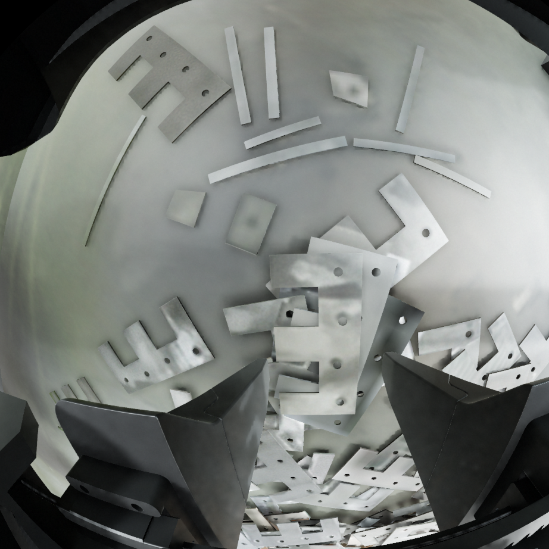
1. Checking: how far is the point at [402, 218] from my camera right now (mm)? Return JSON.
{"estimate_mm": 137}
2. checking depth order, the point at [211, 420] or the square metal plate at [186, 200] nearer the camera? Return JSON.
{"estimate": "point at [211, 420]"}
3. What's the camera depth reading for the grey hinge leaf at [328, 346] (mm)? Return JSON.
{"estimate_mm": 146}
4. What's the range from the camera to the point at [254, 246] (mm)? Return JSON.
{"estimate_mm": 153}
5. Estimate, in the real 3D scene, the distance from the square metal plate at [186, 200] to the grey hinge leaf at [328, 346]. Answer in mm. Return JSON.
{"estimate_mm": 120}
